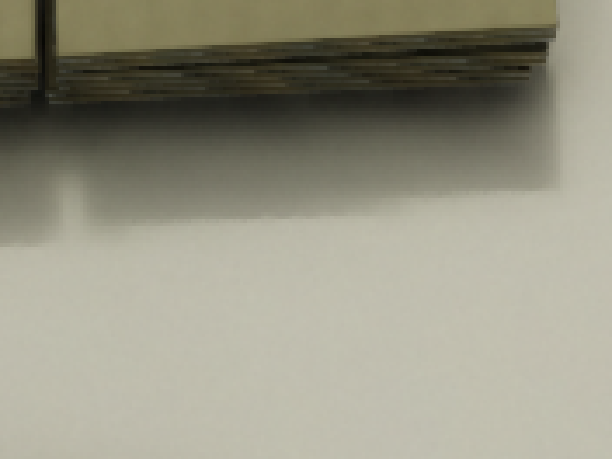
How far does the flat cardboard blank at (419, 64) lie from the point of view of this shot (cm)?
34.6
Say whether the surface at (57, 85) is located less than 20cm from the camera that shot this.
No.
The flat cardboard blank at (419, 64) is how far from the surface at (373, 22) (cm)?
1.4
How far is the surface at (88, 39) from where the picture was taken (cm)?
33.6
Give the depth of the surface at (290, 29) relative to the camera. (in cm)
33.6
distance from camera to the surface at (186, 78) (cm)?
34.6
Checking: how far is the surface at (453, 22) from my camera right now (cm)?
33.6
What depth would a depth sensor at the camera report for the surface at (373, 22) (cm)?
33.6
